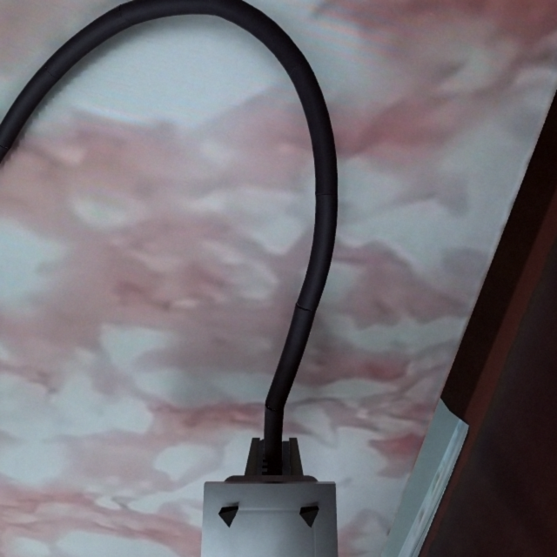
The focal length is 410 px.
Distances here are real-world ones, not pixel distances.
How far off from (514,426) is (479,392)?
0.142 feet

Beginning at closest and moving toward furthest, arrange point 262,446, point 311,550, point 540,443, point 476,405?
1. point 311,550
2. point 262,446
3. point 540,443
4. point 476,405

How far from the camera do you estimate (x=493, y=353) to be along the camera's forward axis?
297 millimetres

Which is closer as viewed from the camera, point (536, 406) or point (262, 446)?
point (262, 446)

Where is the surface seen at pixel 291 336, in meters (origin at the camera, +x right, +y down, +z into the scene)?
(0.005, 0.020, 0.142)

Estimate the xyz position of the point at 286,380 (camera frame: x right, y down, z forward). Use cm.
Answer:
(0.3, 3.6, 14.7)

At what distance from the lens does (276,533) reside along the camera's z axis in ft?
0.270

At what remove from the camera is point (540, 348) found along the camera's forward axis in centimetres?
25.0

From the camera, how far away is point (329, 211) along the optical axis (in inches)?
5.14

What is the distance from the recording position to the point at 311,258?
0.136 meters

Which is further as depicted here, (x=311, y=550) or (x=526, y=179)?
(x=526, y=179)

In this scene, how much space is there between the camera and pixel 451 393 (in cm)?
34.6

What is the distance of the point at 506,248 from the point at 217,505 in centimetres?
28.7

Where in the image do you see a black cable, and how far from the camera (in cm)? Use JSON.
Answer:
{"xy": [281, 43], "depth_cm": 13.1}

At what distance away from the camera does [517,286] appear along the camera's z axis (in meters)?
0.280

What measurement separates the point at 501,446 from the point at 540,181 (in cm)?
17.7

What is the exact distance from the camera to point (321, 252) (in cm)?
13.3

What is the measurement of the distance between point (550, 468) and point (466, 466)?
0.089m
